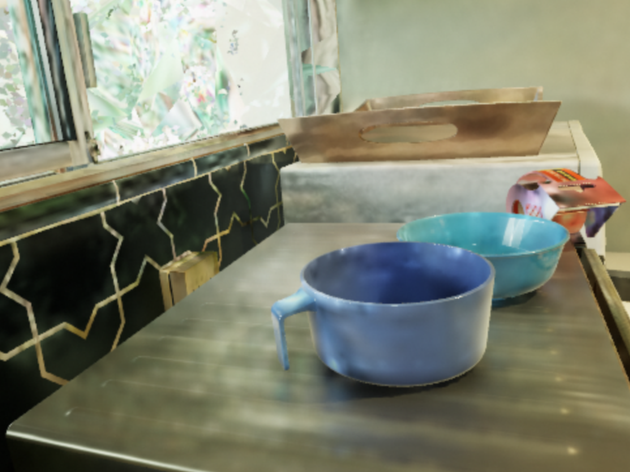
Between the brown tray near (505, 120) and the blue bowl near (359, 307), the lens is nearest to the blue bowl.
Pixel (170, 458) appears at a camera distance of 23.8 cm.
Comparing pixel (618, 223) and pixel (543, 339), the more distant object is pixel (618, 223).
Comparing pixel (290, 398) and pixel (568, 90), the smaller distance from the camera belongs to pixel (290, 398).
Between pixel (579, 326) and pixel (359, 61), the greater distance from the camera belongs to pixel (359, 61).
Going straight from the brown tray near (505, 120) to the blue bowl near (359, 307) covers 46.5 cm.
